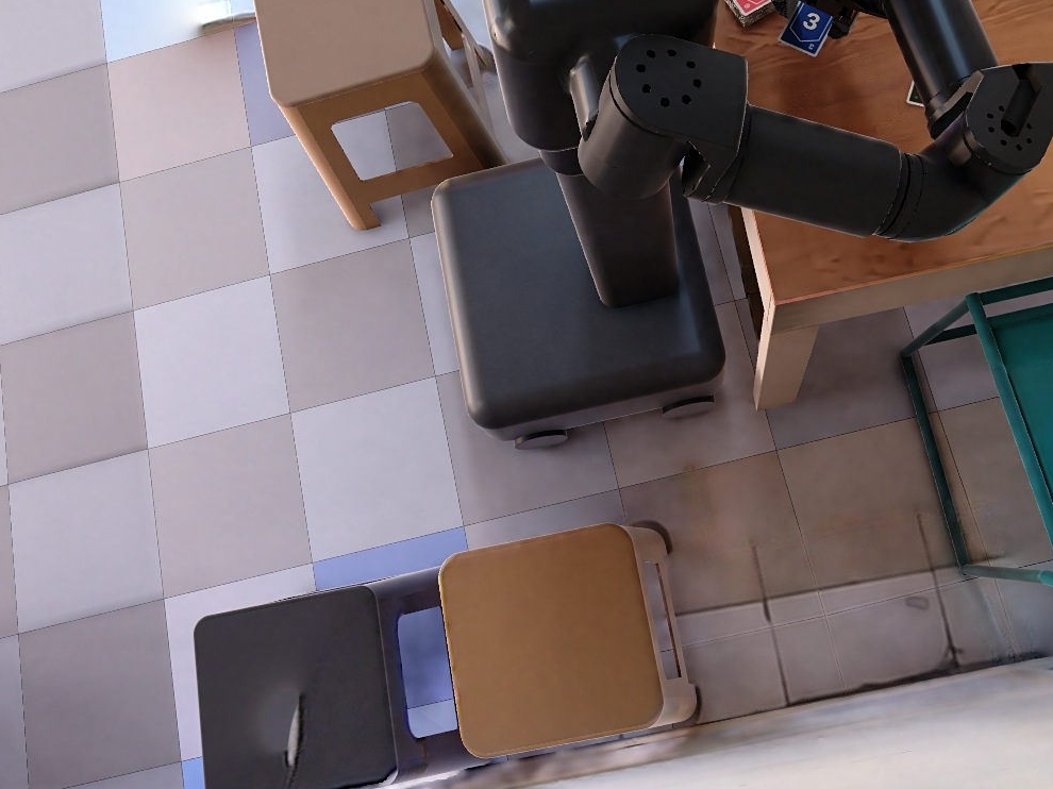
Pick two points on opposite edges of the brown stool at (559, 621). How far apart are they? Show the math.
Physical span ~ 27.9 cm
Opposite edges: (542, 535), (583, 741)
Apparent span = sqrt((583 - 542)**2 + (741 - 535)**2) = 210 px
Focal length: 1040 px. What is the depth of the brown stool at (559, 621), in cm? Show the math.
Distance from the camera = focal length * physical span / apparent span = 1040 * 27.9 / 210 = 138.2 cm
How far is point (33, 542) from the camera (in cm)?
206.0
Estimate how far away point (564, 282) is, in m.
1.79
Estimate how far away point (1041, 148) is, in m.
0.88
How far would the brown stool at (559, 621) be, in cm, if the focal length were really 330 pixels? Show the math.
Distance from the camera = focal length * physical span / apparent span = 330 * 27.9 / 210 = 43.8 cm
